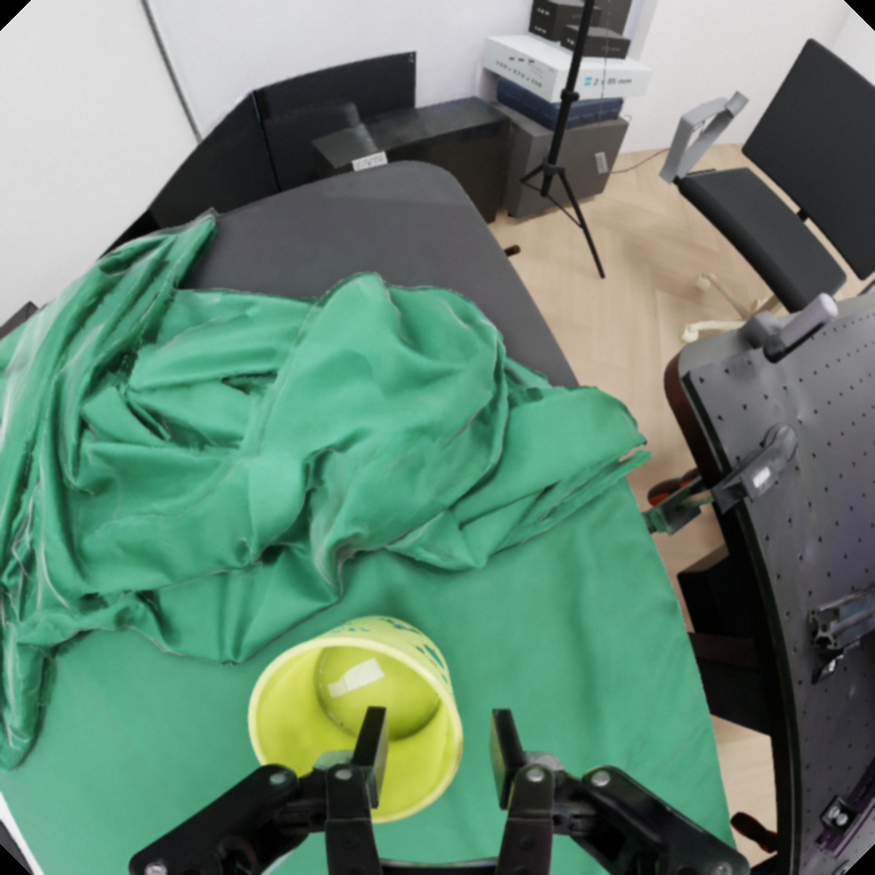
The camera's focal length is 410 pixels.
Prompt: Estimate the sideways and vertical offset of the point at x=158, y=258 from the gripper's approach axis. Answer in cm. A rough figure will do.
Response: It's 25 cm to the left and 28 cm up.

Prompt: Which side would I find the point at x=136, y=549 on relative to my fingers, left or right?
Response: Pretty sure it's left.

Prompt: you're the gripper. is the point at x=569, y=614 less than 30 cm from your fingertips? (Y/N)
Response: Y

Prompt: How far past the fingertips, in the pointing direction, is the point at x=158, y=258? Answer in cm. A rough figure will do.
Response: Something like 14 cm.

